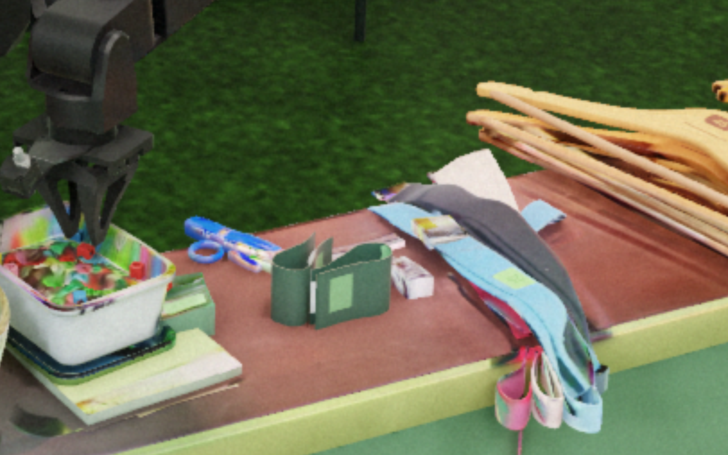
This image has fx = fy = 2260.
At what distance from the camera does the dark grey fabric belt near (461, 205) appear in meters?
Answer: 2.12 m.
What's the distance from my viewpoint to the blue fabric belt near (558, 343) in meters?
Answer: 1.91 m.
Depth reading at the surface at (386, 387) in meters?
Answer: 1.89 m.
How long would a straight line from the surface at (22, 298) to the dark grey fabric belt near (461, 205) be in meters?
Answer: 0.45 m.
what depth is the wooden hanger near (702, 129) at
Give it in meters.
Answer: 2.22 m.
